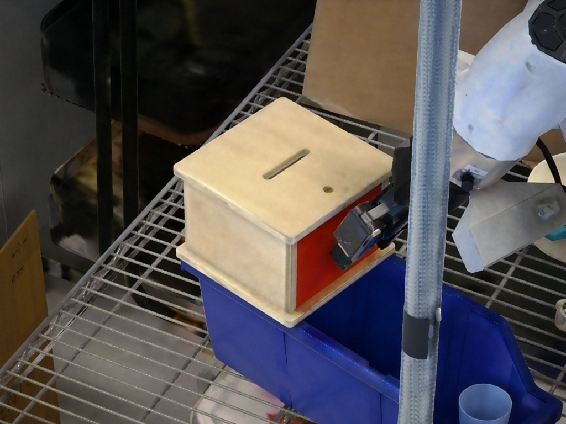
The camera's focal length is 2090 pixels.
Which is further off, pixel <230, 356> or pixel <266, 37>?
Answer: Pixel <266, 37>.
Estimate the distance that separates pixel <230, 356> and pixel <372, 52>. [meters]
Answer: 0.46 meters.
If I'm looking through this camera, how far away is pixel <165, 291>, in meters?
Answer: 3.06 meters.
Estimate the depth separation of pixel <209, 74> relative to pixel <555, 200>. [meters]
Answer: 1.06 meters.
